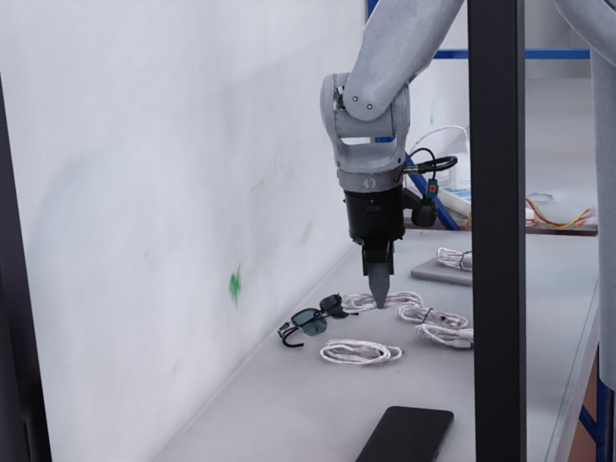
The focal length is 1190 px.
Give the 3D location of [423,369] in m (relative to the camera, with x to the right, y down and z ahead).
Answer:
(0.136, 0.163, 1.395)

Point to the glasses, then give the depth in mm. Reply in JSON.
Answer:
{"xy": [307, 321], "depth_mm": 1500}

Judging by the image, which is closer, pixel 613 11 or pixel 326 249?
pixel 613 11

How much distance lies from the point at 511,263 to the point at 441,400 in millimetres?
591

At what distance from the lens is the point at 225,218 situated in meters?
1.38

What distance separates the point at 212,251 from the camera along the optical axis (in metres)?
1.34

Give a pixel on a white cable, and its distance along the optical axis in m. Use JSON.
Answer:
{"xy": [368, 350], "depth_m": 1.430}

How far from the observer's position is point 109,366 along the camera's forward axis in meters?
1.11

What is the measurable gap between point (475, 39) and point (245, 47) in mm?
732

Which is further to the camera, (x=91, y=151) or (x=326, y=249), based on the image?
(x=326, y=249)

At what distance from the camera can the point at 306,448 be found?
1222 mm

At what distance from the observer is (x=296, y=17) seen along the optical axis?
1571 millimetres

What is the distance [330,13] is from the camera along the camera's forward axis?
1.70 metres

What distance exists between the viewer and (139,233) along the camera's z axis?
116.1cm

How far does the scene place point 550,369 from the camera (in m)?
1.37

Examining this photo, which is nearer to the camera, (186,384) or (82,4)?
(82,4)

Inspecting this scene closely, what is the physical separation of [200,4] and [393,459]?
523 mm

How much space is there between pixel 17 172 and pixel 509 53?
431 mm

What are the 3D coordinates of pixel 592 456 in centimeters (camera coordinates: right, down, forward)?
(64.5, 51.1, 269.7)
